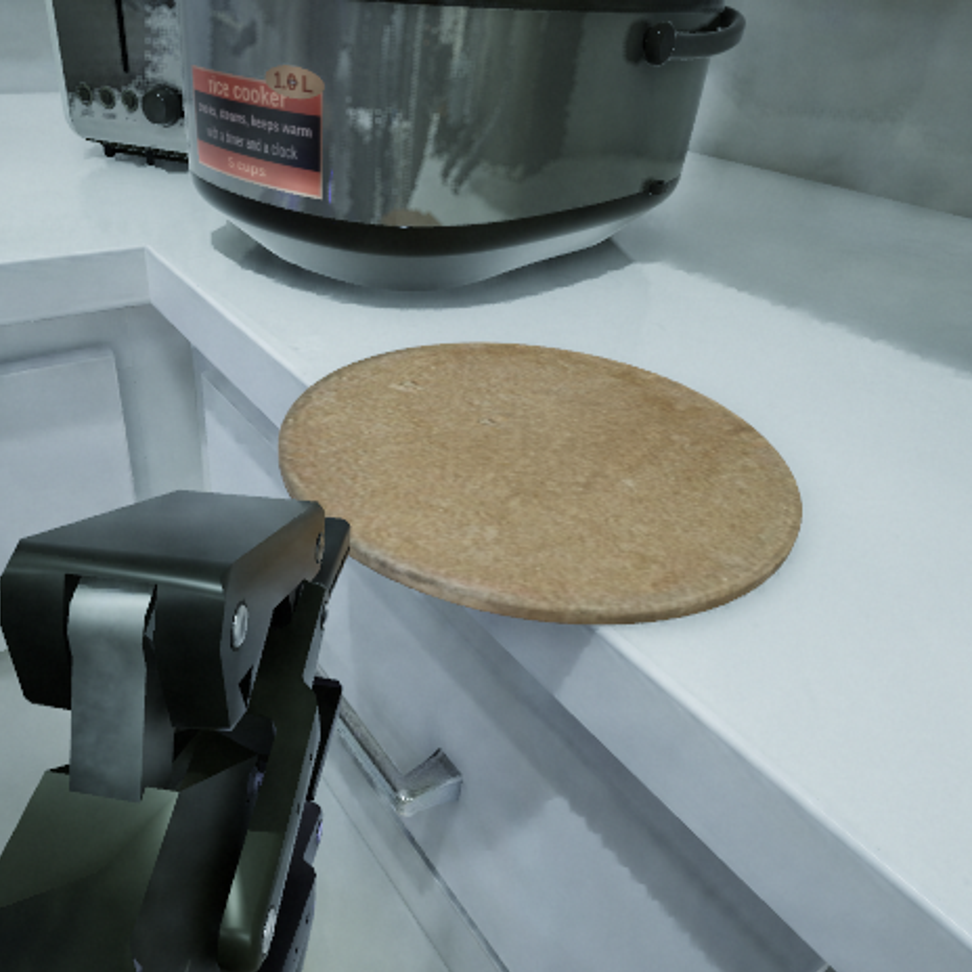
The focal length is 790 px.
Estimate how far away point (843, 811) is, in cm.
17.2
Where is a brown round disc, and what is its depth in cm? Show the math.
Pixel: (681, 491)
Endpoints: (278, 439), (799, 526)
Apparent span = sqrt((799 - 278)^2 + (526 - 439)^2) = 528 px
Physical span ≈ 17.7 cm
Depth = focal length * physical span / apparent span = 790 * 17.7 / 528 = 26.5 cm
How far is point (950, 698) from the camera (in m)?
0.20
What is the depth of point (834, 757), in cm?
18.5
